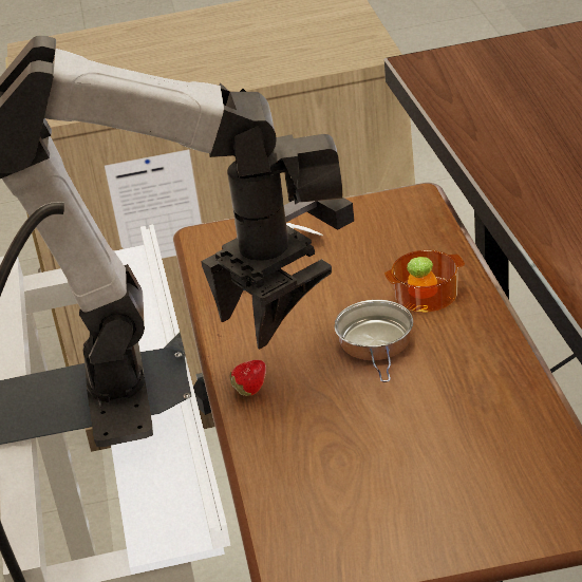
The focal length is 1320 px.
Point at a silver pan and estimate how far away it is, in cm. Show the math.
Position in the image: (373, 336)
Opposite edges: (337, 316), (403, 349)
Size in the image = √((403 − 337)² + (349 − 316)²) = 74 px
Physical size ≈ 9.5 cm
Distance from the camera = focal length × physical size ÷ size in the image = 1320 × 9.5 ÷ 74 = 169.5 cm
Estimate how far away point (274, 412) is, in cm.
154.9
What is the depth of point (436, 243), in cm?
179.1
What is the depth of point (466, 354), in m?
1.590
